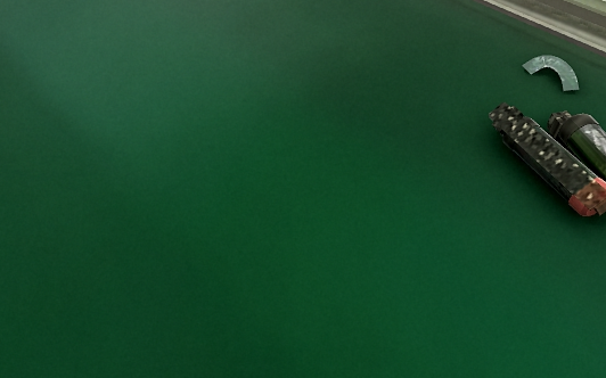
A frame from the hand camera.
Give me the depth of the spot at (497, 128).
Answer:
That's 256 mm.
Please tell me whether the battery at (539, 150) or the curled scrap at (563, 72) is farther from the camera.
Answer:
The curled scrap, it's more distant.
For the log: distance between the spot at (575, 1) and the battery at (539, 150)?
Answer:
Close to 156 mm.
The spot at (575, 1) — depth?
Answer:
333 mm or so.
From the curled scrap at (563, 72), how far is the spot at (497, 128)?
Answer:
I get 76 mm.
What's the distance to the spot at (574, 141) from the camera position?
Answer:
251 mm from the camera.
